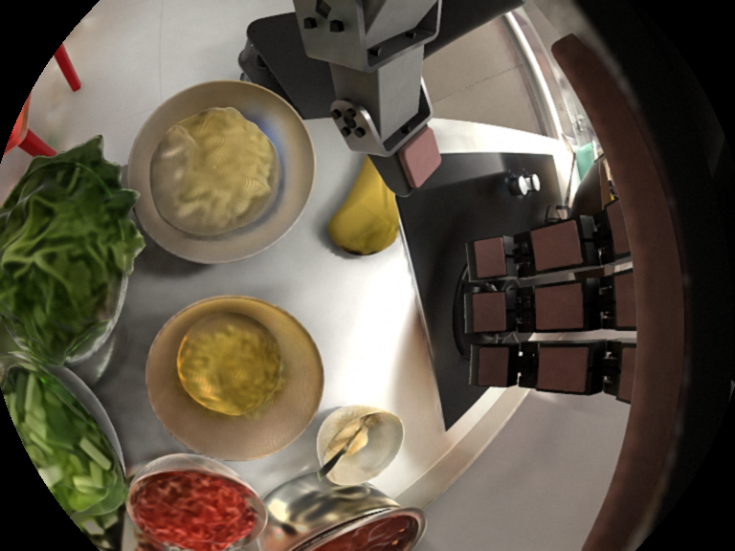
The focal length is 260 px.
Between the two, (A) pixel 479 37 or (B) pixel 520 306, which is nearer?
(B) pixel 520 306

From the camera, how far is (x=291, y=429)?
0.667ft

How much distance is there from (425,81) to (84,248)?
156.6 cm

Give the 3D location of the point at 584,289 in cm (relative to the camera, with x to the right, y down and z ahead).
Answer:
(11.4, 0.7, 10.6)

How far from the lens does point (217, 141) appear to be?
0.545 feet

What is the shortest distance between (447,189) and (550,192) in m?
0.53

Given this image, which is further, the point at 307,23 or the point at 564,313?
the point at 564,313

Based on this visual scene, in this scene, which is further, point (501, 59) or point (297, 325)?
point (501, 59)

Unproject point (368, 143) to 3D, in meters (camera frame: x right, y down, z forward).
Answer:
(0.001, -0.049, 0.089)

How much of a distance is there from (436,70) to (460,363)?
1409 millimetres

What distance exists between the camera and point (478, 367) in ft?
0.48

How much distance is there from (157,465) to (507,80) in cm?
146.6

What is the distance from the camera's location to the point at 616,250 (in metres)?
0.08

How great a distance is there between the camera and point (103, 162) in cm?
10.4

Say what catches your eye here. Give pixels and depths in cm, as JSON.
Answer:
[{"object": "yellow cloth", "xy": [363, 209], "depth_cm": 24.3}, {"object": "pale yellow food", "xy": [202, 187], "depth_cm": 16.7}, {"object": "chopped red chili", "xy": [210, 519], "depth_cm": 13.8}, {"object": "leafy green vegetables", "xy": [79, 228], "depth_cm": 8.8}, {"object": "chopped yellow food", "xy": [229, 361], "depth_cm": 18.7}]

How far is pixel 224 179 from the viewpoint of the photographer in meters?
0.18

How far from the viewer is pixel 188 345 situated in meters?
0.17

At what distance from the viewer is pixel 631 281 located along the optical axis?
74mm
